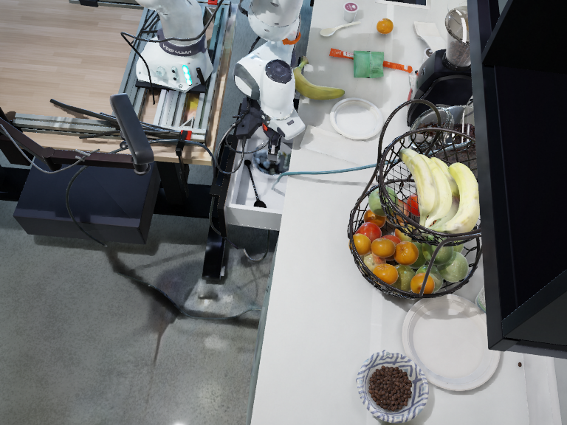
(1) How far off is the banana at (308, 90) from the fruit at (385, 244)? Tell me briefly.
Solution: My estimate is 0.56 metres.
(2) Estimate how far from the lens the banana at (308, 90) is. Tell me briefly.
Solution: I'd estimate 1.54 metres.
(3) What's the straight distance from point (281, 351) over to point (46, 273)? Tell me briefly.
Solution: It's about 1.37 metres.
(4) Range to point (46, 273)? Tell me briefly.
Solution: About 2.18 metres.
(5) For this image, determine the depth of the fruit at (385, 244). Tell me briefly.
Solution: Maybe 1.21 metres.
